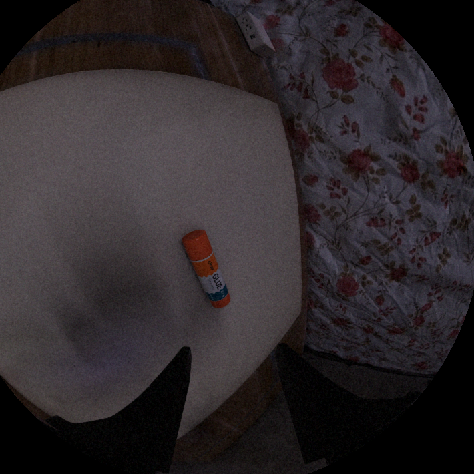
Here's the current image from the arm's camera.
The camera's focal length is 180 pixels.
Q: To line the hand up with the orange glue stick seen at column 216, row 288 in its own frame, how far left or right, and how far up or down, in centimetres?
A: Left by 1 cm / down by 3 cm
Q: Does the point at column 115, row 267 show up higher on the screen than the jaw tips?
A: Yes
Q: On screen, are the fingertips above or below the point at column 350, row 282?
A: Below
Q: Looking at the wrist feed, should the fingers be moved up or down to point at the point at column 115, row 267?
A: Up
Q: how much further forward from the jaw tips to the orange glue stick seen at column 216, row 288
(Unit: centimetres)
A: 12 cm
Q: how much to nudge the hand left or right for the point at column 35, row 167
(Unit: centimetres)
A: Left by 16 cm
